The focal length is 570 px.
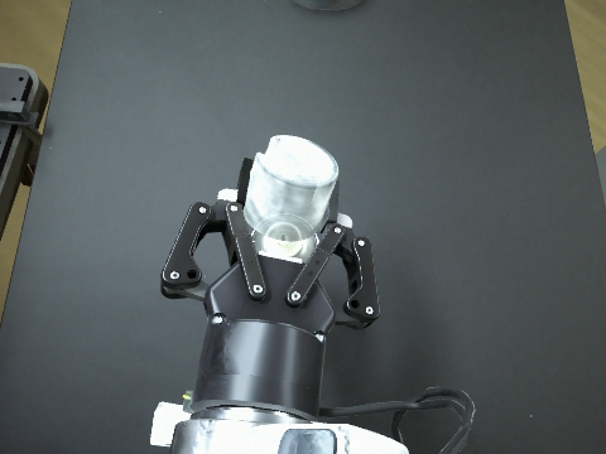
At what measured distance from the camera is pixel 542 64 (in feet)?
2.453

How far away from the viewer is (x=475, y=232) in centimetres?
65.6

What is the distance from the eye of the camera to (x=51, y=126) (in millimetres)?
707

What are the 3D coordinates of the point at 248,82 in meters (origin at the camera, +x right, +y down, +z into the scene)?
(-0.070, -0.186, 0.733)

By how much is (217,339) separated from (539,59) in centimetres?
63.6

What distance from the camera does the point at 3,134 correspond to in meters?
0.684

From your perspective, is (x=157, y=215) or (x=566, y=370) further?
(x=157, y=215)

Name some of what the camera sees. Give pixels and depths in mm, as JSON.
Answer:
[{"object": "translucent cylinder", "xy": [311, 178], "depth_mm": 371}]

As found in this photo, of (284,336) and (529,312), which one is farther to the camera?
(529,312)

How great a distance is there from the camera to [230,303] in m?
0.347

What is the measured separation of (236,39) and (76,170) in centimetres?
26.6

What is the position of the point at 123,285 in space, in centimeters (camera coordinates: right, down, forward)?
(-19.6, 6.4, 63.3)

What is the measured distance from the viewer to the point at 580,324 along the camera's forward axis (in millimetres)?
615

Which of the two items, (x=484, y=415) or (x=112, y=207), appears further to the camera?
(x=112, y=207)

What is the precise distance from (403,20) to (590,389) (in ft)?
1.719

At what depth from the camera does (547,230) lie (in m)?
0.658

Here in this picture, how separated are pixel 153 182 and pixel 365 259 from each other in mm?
379

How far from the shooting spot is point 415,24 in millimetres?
771
